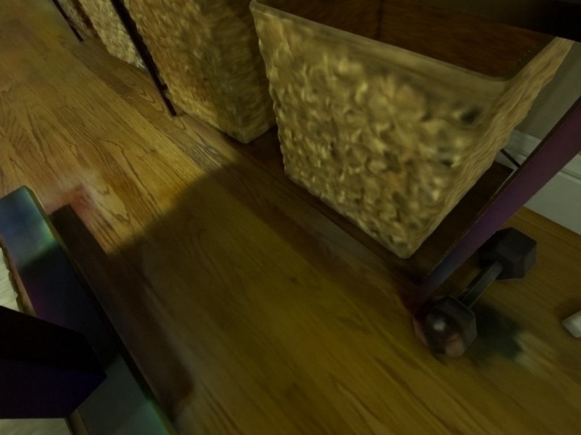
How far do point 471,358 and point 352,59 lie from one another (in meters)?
0.481

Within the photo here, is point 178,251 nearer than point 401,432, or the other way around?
point 401,432

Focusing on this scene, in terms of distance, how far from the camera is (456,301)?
416 mm

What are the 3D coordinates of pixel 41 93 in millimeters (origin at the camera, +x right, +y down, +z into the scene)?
(-958, -476, 1046)

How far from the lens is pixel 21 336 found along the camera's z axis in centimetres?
28.3

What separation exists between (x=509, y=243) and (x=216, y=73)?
606mm

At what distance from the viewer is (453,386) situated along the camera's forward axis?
0.421 m

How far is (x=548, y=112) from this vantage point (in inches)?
18.13

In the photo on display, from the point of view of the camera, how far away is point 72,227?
662 mm

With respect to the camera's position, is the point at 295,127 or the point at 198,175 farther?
the point at 198,175

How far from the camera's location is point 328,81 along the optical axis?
31.3cm

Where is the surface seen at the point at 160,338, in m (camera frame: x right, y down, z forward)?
(-0.237, 0.223, 0.498)

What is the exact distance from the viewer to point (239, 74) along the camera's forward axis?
0.521 meters

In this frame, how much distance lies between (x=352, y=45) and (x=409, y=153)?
0.410 feet

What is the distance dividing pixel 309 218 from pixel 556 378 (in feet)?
1.586

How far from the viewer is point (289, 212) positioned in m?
0.634

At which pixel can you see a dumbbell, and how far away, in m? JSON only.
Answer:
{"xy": [435, 324], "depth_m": 0.404}

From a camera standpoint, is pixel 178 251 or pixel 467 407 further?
pixel 178 251
